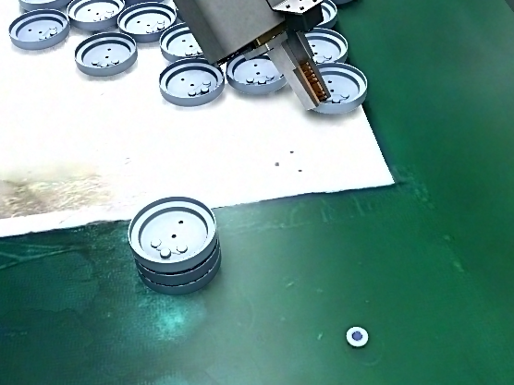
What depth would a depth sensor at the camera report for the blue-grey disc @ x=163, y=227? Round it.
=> Around 52 centimeters
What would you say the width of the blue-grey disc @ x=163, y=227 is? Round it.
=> Around 7 centimeters
